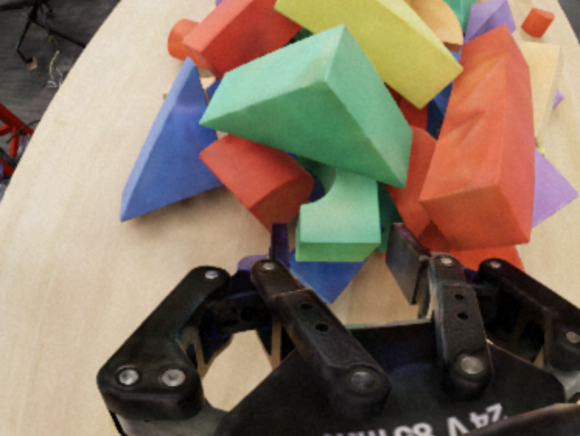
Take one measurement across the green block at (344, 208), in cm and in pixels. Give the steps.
Physical size ≈ 3.7 cm
Opposite edges: (300, 208), (379, 208)
Size in pixels = 379 - 300 = 79 px
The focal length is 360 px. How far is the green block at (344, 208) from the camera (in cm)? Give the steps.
Depth = focal length · physical size / size in pixels = 360 · 3.7 / 79 = 16.9 cm
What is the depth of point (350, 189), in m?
0.165
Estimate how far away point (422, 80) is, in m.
0.186
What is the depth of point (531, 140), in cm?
15.2
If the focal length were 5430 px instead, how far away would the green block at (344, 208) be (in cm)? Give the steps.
Depth = focal length · physical size / size in pixels = 5430 · 3.7 / 79 = 254.3 cm
